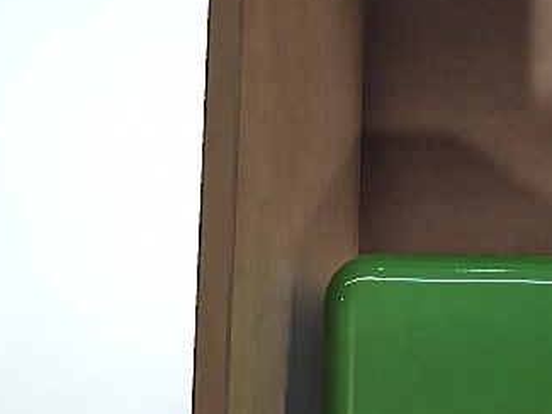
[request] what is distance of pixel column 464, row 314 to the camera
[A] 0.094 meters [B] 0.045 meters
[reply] [A]
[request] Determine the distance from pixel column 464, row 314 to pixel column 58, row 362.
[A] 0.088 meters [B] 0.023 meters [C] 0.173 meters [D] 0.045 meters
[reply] [C]
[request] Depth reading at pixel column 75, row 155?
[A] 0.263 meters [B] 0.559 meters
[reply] [A]
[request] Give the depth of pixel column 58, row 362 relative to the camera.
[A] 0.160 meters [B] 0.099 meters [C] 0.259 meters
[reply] [C]
